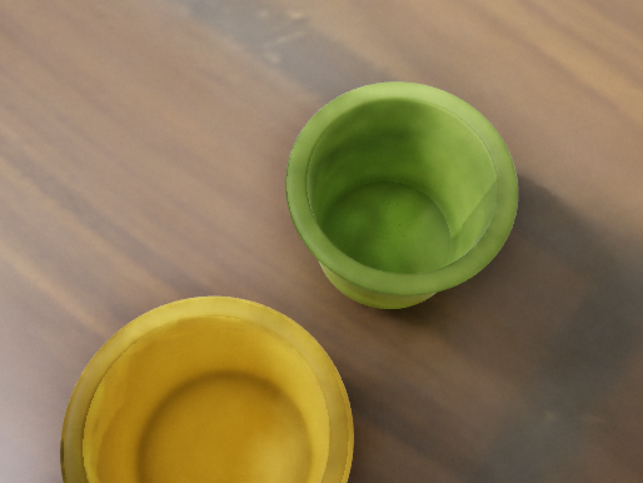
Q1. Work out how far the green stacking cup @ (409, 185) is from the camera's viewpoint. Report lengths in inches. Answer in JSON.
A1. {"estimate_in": 8.9}

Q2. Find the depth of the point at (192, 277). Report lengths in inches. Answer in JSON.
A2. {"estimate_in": 8.6}

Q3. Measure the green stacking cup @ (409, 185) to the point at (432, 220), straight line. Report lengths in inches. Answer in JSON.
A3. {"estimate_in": 0.4}

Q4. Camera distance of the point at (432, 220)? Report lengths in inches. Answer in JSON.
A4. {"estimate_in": 8.8}

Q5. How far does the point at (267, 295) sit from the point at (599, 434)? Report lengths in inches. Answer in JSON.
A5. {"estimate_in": 3.4}

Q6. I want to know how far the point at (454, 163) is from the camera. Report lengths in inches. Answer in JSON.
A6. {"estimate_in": 8.1}

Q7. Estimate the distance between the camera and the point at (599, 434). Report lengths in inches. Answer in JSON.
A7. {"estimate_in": 8.1}

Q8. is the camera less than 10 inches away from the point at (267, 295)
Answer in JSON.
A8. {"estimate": true}

